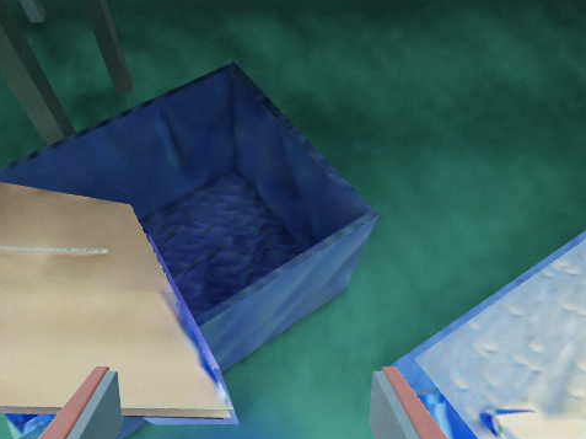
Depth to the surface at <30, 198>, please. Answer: 41.5 centimeters
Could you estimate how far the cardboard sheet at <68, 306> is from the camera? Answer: 36.8 centimeters
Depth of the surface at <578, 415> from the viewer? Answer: 80.3 centimeters
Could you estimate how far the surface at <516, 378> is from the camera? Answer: 82.7 centimeters
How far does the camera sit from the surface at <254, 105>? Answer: 77.8 centimeters
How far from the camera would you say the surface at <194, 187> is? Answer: 98.5 centimeters
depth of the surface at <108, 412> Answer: 11.6 centimeters
